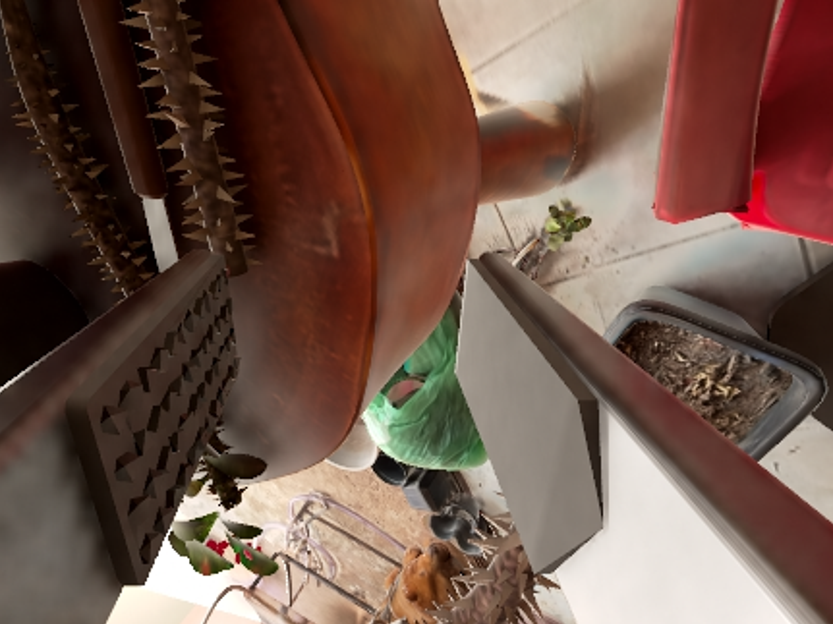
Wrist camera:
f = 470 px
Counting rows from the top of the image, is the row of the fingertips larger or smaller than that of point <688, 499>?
smaller
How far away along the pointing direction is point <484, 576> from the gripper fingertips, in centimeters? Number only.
2
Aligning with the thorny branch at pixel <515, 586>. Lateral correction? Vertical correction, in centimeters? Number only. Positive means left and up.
(-5, -10)
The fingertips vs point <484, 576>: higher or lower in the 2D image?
higher
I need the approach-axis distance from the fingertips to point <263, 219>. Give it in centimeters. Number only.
13
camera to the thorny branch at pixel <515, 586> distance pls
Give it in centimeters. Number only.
15
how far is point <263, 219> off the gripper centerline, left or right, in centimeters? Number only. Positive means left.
4
